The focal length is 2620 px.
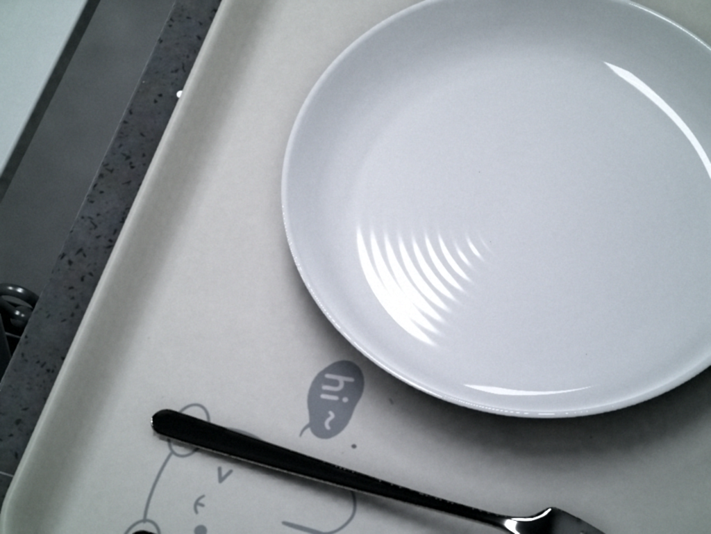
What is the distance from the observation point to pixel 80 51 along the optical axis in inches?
80.99

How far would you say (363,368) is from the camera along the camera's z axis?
3.069ft

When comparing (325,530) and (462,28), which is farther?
(462,28)

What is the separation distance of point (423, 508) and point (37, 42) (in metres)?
0.33

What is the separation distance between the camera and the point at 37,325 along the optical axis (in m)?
0.94

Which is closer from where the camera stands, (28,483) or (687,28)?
(28,483)

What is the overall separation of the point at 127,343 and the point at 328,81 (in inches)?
4.82

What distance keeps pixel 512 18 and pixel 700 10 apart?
0.254ft

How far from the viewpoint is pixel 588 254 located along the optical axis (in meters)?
0.95

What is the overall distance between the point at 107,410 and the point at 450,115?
0.568 ft

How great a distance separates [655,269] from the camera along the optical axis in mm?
950

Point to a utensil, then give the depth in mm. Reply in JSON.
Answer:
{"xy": [307, 468], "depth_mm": 907}

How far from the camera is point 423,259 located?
3.122 ft

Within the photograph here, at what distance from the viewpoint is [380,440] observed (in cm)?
92.1

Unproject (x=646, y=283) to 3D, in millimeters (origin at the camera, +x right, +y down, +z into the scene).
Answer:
(105, 6, 947)

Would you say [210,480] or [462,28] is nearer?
[210,480]

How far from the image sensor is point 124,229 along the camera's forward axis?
37.20 inches

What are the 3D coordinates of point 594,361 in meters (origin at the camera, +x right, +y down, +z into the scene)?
(0.085, 0.034, 0.931)
